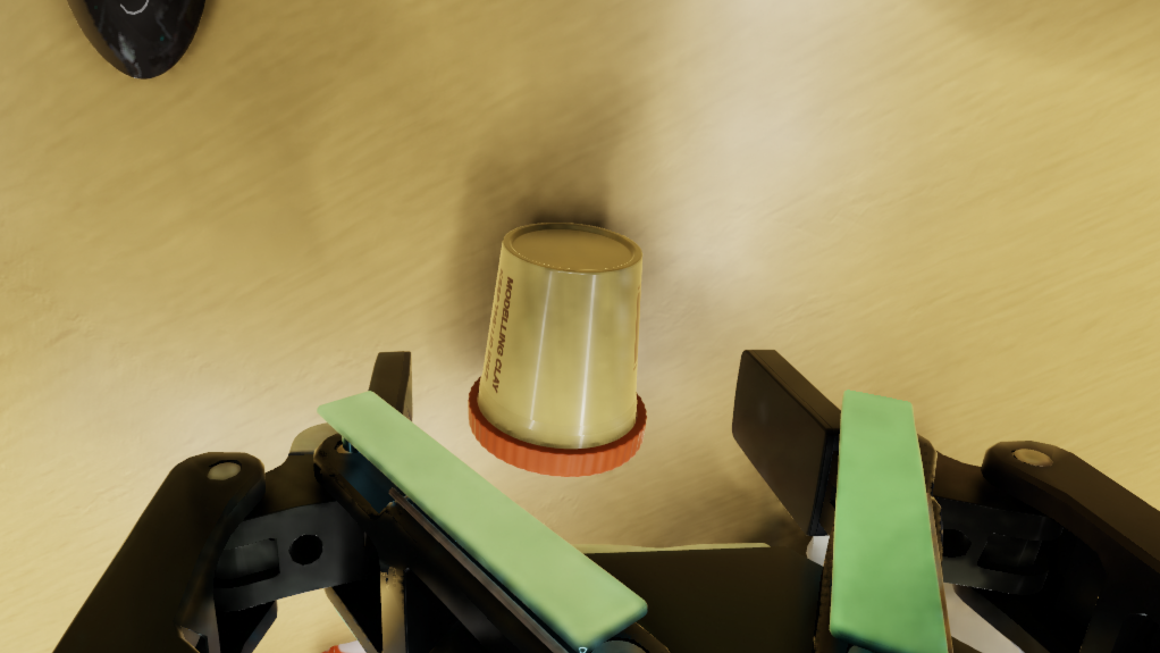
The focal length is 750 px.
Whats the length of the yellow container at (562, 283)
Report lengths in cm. It measures roughly 6.2 cm.
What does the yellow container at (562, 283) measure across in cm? Around 3.9 cm across.
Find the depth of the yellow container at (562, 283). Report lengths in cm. 17.9 cm or so.
